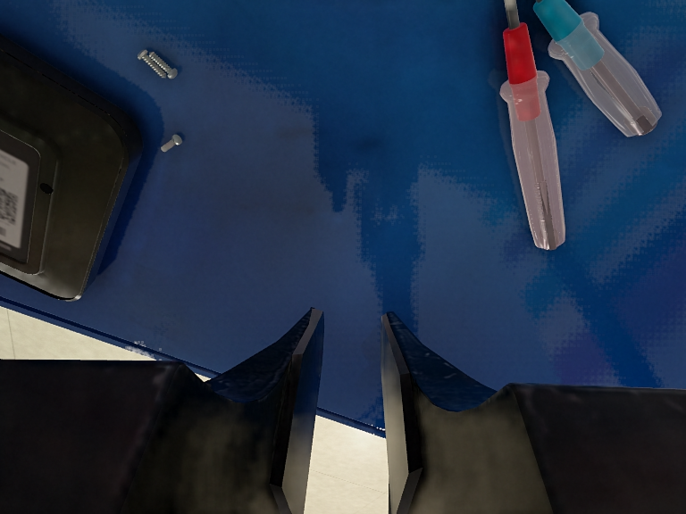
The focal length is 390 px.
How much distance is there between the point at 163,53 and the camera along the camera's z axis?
0.137m

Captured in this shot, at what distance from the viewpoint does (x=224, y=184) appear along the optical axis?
0.167 m

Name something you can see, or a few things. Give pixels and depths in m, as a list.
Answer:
- red collared clear screwdriver (534, 83): 0.118 m
- black router body shell (133, 133): 0.148 m
- teal collared clear screwdriver (612, 77): 0.115 m

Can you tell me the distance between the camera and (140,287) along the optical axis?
212 millimetres

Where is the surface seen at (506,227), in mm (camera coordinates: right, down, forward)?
(69, -12, 165)

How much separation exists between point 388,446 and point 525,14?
13.7 cm

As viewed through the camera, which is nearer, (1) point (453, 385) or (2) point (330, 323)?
(1) point (453, 385)

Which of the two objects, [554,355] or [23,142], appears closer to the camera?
[23,142]

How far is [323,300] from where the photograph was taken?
8.00 inches

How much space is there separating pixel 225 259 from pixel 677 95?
0.611ft

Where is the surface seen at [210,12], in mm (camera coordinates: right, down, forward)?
(-43, -79, 127)

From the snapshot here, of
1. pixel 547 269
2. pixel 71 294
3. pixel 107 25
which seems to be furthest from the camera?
pixel 71 294

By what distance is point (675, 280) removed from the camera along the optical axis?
17.2cm

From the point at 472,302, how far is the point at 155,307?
0.171m

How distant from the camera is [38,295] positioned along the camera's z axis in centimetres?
22.6

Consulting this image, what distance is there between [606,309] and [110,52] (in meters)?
0.233

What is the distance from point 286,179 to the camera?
6.39 inches

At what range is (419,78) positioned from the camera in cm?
13.3
